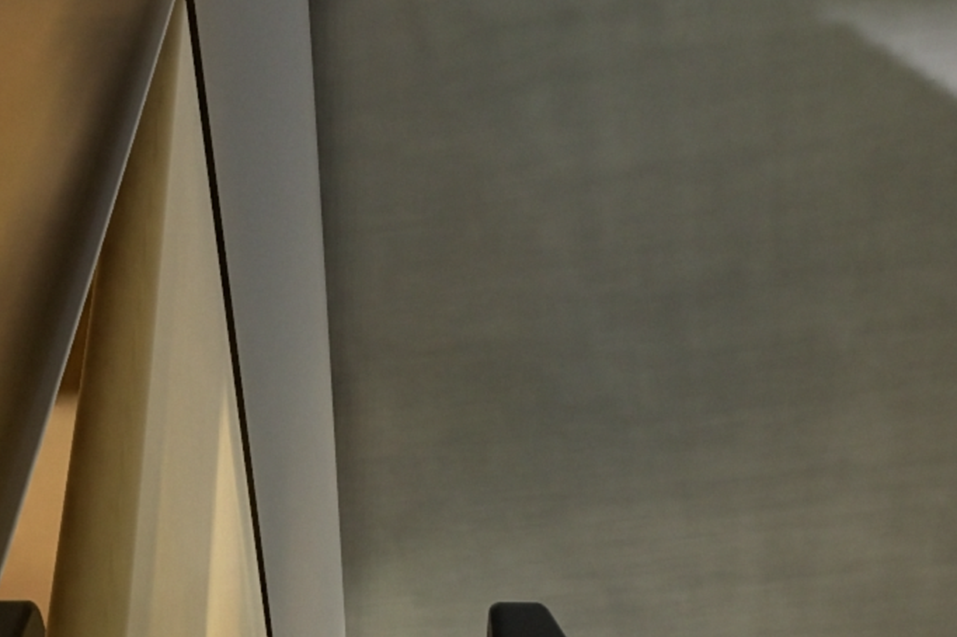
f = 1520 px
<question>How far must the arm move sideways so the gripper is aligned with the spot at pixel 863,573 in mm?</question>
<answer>65 to the right</answer>
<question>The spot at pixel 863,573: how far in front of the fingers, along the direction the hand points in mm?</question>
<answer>47</answer>
